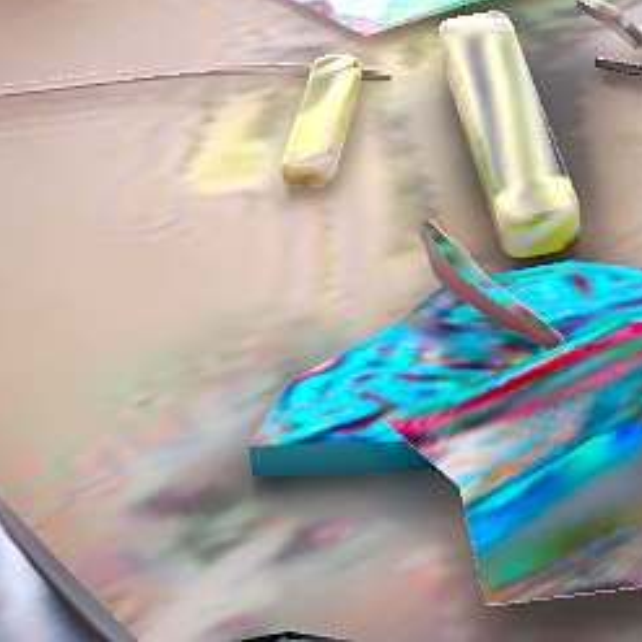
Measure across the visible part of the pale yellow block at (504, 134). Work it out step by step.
True size ≈ 2.3 cm
Opposite edges: (470, 146), (548, 120)
Size in the image = √((548 − 470)² + (146 − 120)²) = 82 px
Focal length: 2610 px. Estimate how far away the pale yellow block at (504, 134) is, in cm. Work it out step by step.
Depth = focal length × true size / size in the image = 2610 × 2.3 / 82 = 73.2 cm
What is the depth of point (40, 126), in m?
0.774
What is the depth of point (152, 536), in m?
0.620
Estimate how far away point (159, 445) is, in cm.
64.8
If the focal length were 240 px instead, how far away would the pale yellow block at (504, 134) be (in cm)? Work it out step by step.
Depth = focal length × true size / size in the image = 240 × 2.3 / 82 = 6.7 cm
